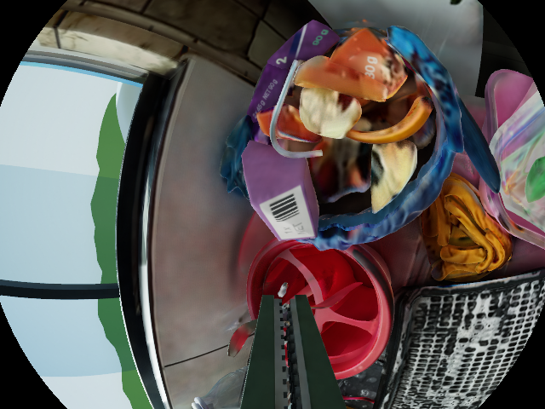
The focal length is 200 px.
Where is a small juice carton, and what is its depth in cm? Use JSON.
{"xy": [285, 198], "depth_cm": 11.4}
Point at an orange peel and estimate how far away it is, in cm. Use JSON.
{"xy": [417, 121], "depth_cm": 7.7}
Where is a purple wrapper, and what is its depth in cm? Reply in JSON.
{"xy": [304, 39], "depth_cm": 12.7}
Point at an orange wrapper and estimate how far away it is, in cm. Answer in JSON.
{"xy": [366, 54], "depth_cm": 10.5}
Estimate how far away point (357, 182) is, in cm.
13.2
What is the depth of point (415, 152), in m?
0.094
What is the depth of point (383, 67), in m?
0.102
